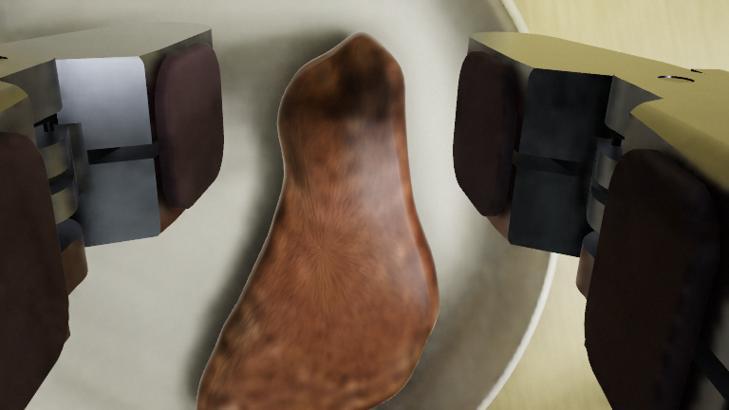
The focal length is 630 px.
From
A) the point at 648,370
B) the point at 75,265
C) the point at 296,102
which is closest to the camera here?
the point at 648,370

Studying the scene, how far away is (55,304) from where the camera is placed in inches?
3.08

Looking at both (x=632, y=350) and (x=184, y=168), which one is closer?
(x=632, y=350)

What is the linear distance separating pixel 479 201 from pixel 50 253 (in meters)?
0.079

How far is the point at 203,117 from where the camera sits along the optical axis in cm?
12.9

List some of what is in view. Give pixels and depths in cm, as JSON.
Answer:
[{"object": "brown meat slice", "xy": [318, 306], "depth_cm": 20.3}]

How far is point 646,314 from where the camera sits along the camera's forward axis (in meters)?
0.066

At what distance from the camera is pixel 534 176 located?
0.368 feet

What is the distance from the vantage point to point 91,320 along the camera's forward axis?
0.732 feet

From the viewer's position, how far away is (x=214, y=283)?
22.3 cm

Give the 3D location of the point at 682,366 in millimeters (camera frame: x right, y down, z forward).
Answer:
(31, 16, 61)

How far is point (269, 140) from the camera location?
0.707 feet

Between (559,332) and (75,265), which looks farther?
(559,332)

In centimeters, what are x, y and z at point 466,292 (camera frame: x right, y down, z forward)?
(3.6, 3.1, 22.3)

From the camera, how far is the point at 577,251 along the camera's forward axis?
4.48 inches

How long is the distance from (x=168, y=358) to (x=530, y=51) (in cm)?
16.9

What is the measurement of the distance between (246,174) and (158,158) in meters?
0.104

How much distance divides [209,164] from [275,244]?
7.3 cm
